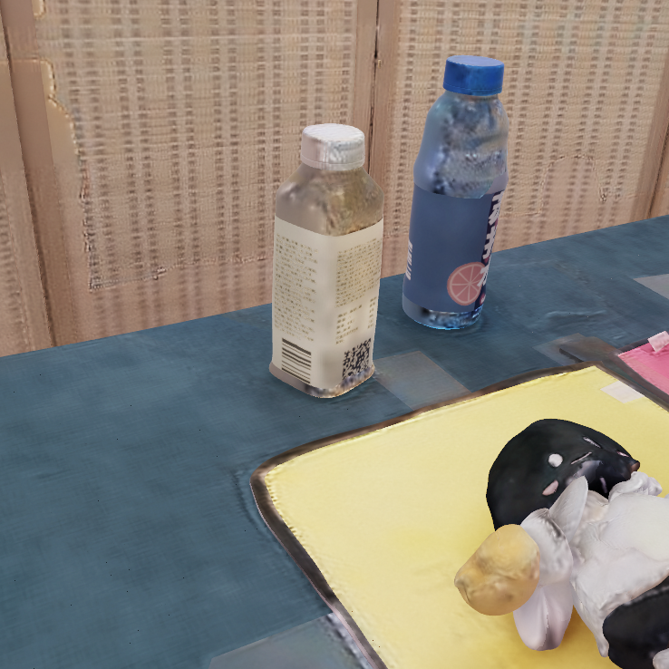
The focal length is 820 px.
The depth of the blue bottle at (x=449, y=169) is 59.0 cm.
The vector from the surface at (x=551, y=230) to the beige bottle at (x=346, y=274) has a length of 95.2 cm.
Weighing the surface at (x=573, y=552) against the beige bottle at (x=346, y=274) for camera distance, the nearer is the surface at (x=573, y=552).
Between the surface at (x=473, y=500) and the surface at (x=664, y=85), the one that lies farther from the camera is the surface at (x=664, y=85).
